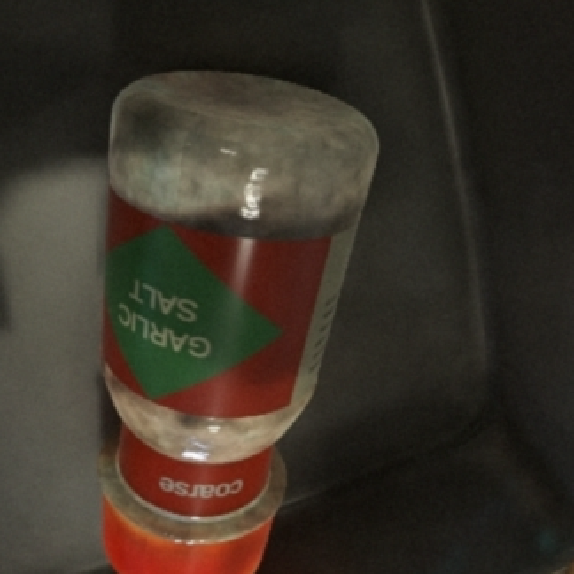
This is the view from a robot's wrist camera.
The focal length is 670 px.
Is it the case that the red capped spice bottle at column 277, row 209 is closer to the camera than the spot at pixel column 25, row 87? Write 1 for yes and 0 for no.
1
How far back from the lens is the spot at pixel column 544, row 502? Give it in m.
around 0.183 meters
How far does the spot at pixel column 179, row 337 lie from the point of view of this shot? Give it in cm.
around 10.9 centimeters
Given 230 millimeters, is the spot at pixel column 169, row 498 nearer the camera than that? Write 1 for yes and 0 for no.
1
